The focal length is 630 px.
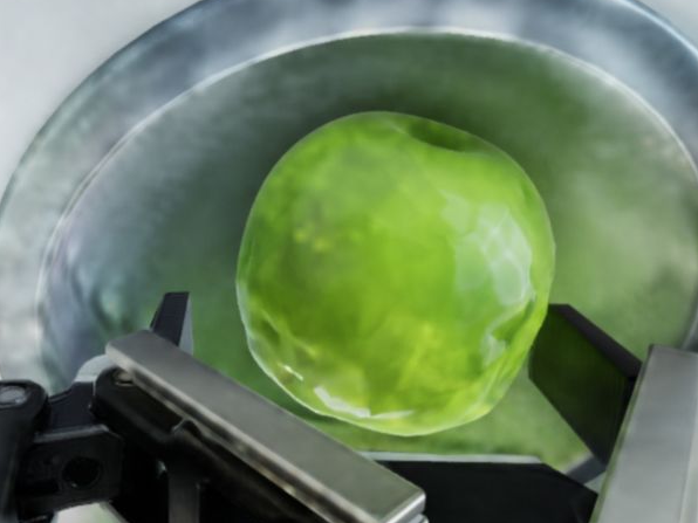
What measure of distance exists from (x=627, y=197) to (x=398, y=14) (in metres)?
0.085

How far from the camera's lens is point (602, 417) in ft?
0.457

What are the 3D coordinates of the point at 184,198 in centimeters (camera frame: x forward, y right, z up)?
(17.1, -4.6, 1.8)

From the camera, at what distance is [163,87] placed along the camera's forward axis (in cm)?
9.9

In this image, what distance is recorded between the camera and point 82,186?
0.353 feet

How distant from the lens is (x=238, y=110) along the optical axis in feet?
0.517

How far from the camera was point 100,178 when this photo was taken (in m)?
0.130

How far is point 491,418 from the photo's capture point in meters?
0.199

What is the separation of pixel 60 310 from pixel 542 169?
0.414 ft

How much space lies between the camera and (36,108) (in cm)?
10.0

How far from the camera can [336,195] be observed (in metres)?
0.129

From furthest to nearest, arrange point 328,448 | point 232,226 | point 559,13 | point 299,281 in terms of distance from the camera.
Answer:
point 232,226 > point 299,281 > point 559,13 > point 328,448

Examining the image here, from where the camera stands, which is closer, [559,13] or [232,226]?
[559,13]

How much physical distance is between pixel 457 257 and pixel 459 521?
5.2cm

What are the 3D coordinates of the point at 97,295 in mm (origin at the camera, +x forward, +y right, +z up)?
(156, -65, -9)

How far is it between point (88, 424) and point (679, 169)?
119 millimetres

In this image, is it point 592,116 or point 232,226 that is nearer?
point 592,116

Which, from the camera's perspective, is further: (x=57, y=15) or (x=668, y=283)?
(x=668, y=283)

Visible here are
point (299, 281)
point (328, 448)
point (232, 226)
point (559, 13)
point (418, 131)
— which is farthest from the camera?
point (232, 226)

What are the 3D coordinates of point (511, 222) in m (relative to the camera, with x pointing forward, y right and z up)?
(0.131, 0.032, 0.008)

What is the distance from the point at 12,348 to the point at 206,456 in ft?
0.221

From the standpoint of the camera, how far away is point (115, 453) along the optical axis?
102 millimetres

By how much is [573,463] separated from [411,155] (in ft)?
0.331
